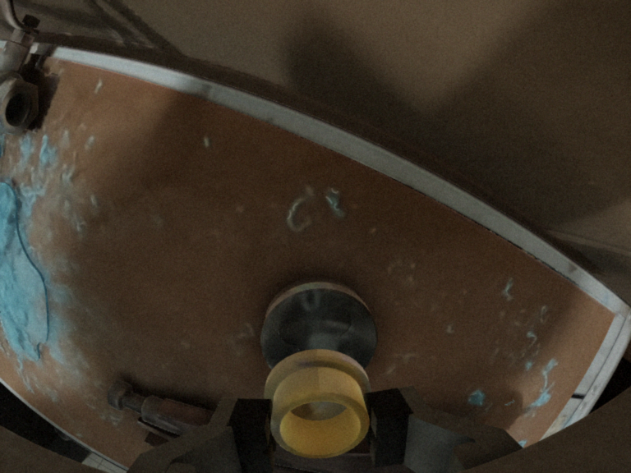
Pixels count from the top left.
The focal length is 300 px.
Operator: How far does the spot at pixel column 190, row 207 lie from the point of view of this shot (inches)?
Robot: roughly 5.1 in
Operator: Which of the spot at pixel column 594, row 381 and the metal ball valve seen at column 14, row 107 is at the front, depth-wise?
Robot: the metal ball valve seen at column 14, row 107
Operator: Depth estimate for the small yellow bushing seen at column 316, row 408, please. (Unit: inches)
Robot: roughly 3.4 in
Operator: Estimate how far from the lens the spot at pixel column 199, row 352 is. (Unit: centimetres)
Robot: roughly 14.1 cm
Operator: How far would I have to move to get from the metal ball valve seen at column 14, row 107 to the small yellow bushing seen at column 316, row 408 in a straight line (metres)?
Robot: roughly 0.219 m
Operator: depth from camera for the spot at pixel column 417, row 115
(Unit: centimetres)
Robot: roughly 17.7 cm
